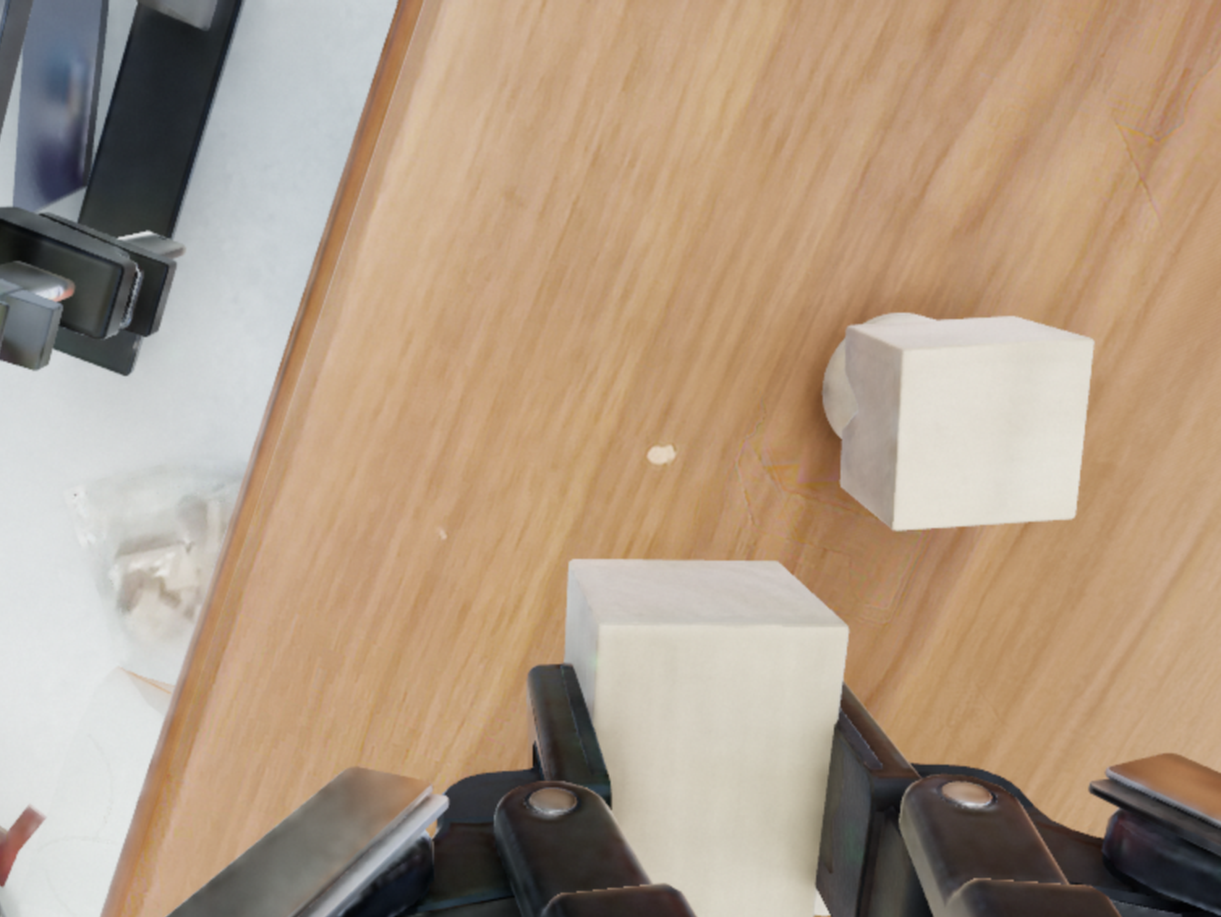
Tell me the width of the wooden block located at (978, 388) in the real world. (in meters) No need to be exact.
0.04 m.

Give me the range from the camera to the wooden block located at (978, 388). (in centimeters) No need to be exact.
19 cm.

